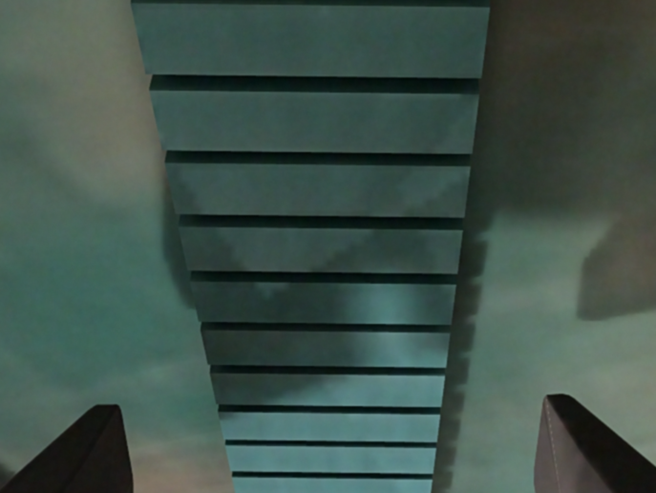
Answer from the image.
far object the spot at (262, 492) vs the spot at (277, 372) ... spot at (262, 492)
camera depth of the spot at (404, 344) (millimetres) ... 104
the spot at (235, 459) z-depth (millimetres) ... 125
